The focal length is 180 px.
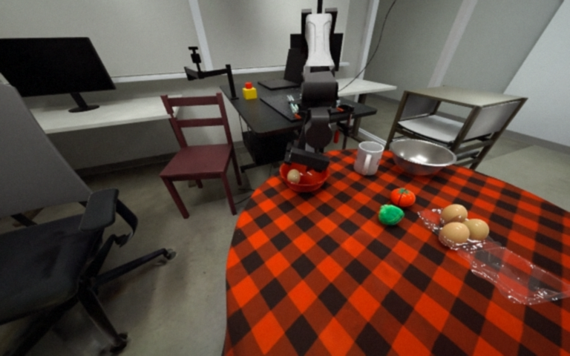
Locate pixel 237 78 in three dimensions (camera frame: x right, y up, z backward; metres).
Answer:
(-0.534, 1.132, -2.011)

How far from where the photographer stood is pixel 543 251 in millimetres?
398

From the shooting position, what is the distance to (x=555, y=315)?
306mm

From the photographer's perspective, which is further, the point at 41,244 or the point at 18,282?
the point at 41,244

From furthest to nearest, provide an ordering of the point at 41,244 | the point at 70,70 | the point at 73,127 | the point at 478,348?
1. the point at 70,70
2. the point at 73,127
3. the point at 41,244
4. the point at 478,348

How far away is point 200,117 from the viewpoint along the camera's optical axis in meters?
2.097

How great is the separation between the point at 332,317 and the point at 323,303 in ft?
0.083

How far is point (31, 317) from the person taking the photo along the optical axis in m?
0.943

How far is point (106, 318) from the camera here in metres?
0.828

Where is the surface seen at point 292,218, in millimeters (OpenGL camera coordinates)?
(22, -113, -494)

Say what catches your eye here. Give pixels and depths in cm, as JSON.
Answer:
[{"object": "green broccoli", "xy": [384, 212], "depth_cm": 45.3}, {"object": "white mug", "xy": [367, 163], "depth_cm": 57.9}, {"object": "clear egg carton", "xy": [491, 263], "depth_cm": 37.2}, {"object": "steel bowl", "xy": [410, 150], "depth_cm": 71.0}]

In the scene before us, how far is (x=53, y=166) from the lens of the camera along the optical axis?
77.0 centimetres

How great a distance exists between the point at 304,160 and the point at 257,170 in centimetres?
164.0

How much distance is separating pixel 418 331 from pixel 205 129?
7.889ft

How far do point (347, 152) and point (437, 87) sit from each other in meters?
1.339

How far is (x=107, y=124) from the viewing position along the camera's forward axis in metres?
1.238

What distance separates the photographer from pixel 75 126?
1.184 m

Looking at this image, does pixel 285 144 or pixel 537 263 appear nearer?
pixel 537 263
